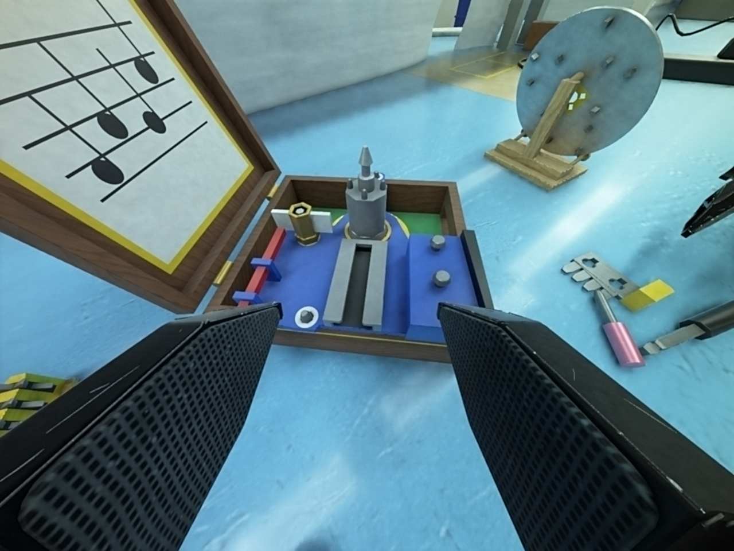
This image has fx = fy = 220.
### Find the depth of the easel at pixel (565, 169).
Approx. 25.4cm

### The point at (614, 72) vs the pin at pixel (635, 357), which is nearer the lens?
The pin at pixel (635, 357)

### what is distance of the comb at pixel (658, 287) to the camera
Approx. 16.1cm

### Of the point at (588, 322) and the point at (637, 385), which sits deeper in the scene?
The point at (588, 322)

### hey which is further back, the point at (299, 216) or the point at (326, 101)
The point at (326, 101)

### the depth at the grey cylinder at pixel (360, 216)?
Approx. 13.4cm

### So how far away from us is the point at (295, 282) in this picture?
Approx. 13.3cm

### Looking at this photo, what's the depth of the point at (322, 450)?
Approx. 12.4cm

